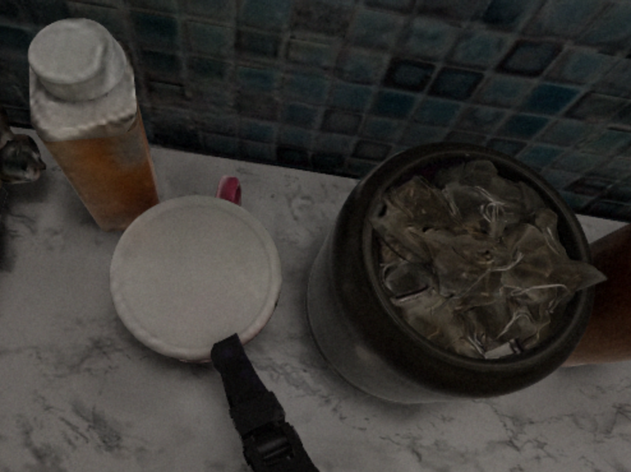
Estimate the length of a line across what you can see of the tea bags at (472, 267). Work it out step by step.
Actual size ~ 4.5 cm
Edge pixels: (464, 229), (481, 306)
Size in pixels = sqrt((481 - 464)**2 + (306 - 229)**2) = 79 px
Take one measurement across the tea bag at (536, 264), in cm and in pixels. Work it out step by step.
Actual size ~ 5.1 cm
Edge pixels: (506, 236), (572, 298)
Size in pixels = sqrt((572 - 506)**2 + (298 - 236)**2) = 91 px
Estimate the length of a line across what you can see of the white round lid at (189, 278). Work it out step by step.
Actual size ~ 11.2 cm
Edge pixels: (115, 309), (274, 244)
Size in pixels = sqrt((274 - 115)**2 + (309 - 244)**2) = 172 px
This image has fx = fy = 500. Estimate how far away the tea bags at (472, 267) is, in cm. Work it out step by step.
Depth = focal length * actual size / size in pixels = 500 * 4.5 / 79 = 28.5 cm
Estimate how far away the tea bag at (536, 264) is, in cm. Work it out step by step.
Depth = focal length * actual size / size in pixels = 500 * 5.1 / 91 = 28.0 cm
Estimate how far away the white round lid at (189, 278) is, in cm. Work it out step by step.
Depth = focal length * actual size / size in pixels = 500 * 11.2 / 172 = 32.6 cm
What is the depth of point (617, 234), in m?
0.33
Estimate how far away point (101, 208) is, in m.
0.38
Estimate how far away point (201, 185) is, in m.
0.44
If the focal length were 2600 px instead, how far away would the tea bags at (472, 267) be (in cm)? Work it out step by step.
Depth = focal length * actual size / size in pixels = 2600 * 4.5 / 79 = 148.1 cm
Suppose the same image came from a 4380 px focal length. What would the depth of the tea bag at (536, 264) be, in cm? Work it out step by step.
Depth = focal length * actual size / size in pixels = 4380 * 5.1 / 91 = 245.5 cm
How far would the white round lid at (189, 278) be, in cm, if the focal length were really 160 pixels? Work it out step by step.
Depth = focal length * actual size / size in pixels = 160 * 11.2 / 172 = 10.4 cm
